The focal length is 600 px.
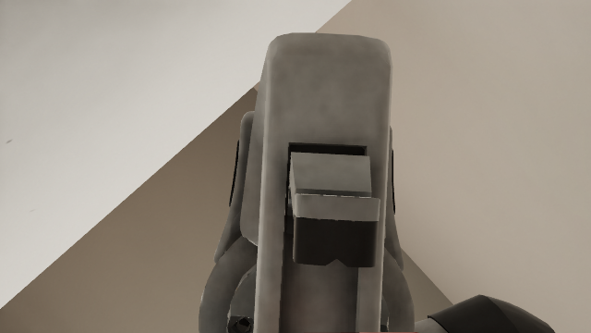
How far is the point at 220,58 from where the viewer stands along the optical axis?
1.718ft

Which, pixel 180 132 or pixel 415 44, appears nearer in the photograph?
pixel 180 132

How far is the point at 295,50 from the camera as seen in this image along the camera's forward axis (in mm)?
173

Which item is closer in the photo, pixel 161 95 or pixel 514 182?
pixel 161 95

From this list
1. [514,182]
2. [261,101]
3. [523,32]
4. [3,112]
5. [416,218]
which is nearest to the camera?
[261,101]

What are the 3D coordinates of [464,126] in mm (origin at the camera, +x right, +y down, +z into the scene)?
(324, -77, 1154)

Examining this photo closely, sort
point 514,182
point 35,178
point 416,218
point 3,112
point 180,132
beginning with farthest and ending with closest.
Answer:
point 416,218
point 514,182
point 180,132
point 35,178
point 3,112

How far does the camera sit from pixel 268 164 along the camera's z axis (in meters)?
0.172

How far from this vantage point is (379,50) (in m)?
0.175

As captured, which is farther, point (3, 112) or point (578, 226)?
point (578, 226)

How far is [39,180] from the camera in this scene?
42.8cm

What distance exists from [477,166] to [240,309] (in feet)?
3.611

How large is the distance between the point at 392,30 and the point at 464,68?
172 mm

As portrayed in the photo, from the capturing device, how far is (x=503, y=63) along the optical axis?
883 mm

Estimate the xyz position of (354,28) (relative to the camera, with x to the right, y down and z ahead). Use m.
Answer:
(0.121, -0.284, 1.239)

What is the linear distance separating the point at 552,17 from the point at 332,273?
2.149ft

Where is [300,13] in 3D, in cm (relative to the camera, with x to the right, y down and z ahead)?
(0.5, -15.5, 61.2)

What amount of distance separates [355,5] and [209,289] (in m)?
0.985

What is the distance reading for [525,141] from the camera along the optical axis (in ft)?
3.295

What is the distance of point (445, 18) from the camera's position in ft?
3.021

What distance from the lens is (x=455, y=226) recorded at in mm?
1699

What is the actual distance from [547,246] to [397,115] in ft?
1.423

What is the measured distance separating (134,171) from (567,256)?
0.944 m
